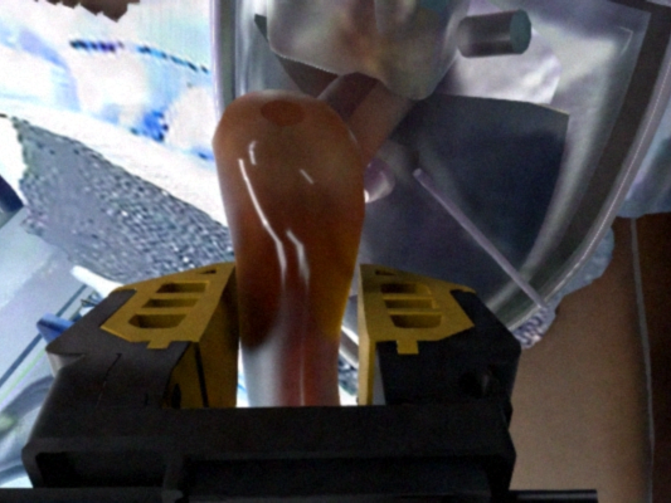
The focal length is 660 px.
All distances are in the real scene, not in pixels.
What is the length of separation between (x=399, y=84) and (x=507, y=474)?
9.1cm

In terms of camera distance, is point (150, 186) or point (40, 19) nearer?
point (40, 19)

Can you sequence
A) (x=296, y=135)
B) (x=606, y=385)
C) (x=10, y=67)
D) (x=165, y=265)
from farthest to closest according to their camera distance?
(x=165, y=265)
(x=10, y=67)
(x=606, y=385)
(x=296, y=135)

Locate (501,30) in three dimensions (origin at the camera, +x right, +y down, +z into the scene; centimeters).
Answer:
(3.4, -4.5, 13.5)

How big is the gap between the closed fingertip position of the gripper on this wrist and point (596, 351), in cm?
24.3

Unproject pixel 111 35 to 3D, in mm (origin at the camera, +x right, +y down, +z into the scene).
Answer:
(-152, -147, 446)

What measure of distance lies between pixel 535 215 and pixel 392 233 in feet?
0.14

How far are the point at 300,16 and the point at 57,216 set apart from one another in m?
0.57

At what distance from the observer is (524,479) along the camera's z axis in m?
0.48

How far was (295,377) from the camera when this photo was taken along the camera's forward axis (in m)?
0.17

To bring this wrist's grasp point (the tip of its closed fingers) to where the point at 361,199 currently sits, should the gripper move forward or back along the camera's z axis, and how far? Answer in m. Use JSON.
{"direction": "back", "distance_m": 0.054}

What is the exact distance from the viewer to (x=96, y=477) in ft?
0.33

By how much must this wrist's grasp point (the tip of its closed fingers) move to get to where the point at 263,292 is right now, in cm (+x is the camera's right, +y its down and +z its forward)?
(-0.6, -0.1, -3.9)

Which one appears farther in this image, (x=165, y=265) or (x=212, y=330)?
(x=165, y=265)

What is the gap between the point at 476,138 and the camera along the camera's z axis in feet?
0.56

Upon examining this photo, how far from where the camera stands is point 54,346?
0.375 feet

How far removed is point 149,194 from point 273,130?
17.66 inches

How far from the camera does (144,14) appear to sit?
410 millimetres

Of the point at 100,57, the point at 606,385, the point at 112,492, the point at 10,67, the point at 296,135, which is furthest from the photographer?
the point at 10,67

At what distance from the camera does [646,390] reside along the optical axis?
0.39 meters

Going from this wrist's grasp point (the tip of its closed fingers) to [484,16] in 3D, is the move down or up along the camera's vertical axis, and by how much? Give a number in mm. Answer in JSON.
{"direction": "up", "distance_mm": 59}

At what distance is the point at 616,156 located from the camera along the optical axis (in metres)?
0.19

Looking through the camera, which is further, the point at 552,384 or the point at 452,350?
the point at 552,384

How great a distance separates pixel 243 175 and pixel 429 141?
75mm

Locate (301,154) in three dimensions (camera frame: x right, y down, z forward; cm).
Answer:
(-0.6, -1.7, 11.2)

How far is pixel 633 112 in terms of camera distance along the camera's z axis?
17.9cm

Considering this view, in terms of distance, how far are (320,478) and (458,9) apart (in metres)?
0.11
